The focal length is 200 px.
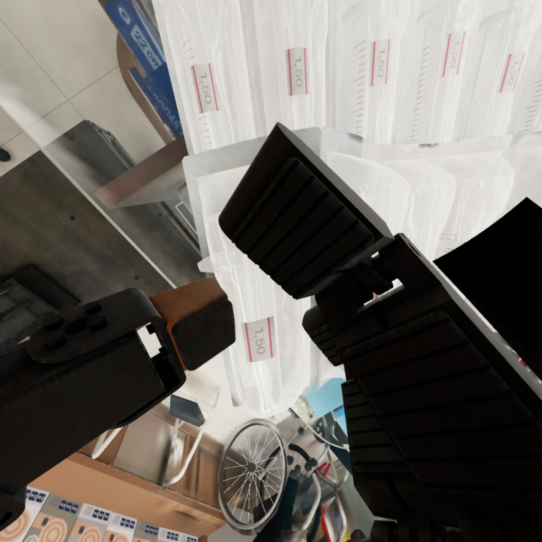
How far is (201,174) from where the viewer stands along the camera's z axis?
7.6 cm

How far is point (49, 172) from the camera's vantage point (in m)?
0.523

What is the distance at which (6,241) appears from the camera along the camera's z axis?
553 mm

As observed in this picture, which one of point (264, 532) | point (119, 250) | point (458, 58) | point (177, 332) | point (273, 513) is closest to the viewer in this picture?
point (177, 332)

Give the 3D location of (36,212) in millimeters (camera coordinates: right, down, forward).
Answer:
(-635, -159, 546)

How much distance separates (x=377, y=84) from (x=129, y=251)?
28.41 inches

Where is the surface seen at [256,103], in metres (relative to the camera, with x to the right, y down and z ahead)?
(-0.010, -0.109, 0.132)

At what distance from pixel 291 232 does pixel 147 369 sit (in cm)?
6.0

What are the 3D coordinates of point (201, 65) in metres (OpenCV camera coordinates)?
(-0.035, -0.103, 0.101)

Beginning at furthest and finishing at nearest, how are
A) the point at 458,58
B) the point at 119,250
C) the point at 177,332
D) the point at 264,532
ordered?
the point at 264,532 > the point at 119,250 > the point at 458,58 > the point at 177,332

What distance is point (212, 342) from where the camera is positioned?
73mm

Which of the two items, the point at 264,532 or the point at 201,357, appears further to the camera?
the point at 264,532

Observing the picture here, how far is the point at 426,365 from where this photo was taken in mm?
34

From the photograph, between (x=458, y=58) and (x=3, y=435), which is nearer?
(x=3, y=435)

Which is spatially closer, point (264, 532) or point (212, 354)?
point (212, 354)

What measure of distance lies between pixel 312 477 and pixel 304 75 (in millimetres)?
1797

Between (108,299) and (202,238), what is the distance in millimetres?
39

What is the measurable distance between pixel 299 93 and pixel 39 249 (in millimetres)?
822

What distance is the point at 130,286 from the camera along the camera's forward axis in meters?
0.669

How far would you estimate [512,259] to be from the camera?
13 millimetres

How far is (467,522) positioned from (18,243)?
914 mm

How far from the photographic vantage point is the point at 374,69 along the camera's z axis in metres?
0.119

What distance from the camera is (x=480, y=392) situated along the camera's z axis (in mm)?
30
